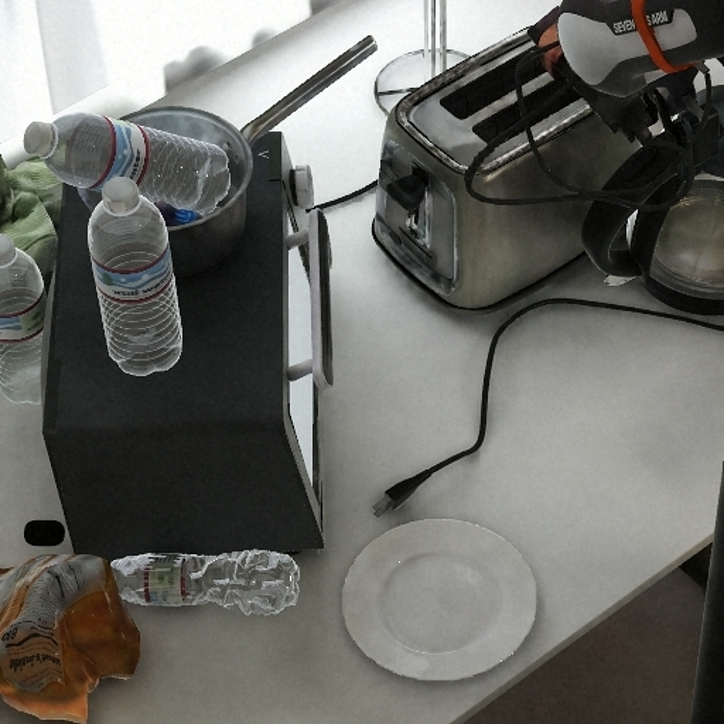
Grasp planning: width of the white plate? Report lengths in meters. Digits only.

0.17

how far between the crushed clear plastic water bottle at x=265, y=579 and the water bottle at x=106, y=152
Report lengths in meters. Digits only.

0.39

